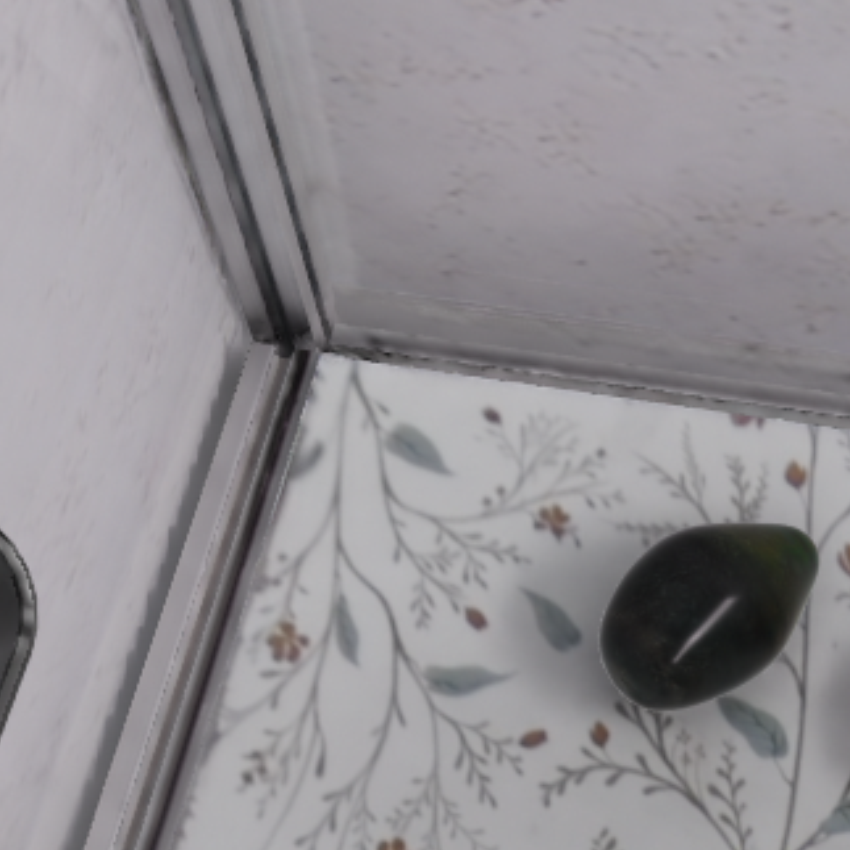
How long is the dark green avocado @ 685,630 in actual size, in centimeters?
8.6 centimeters

3 centimeters wide hole, the dark green avocado @ 685,630 pass or not
(Y/N)
N

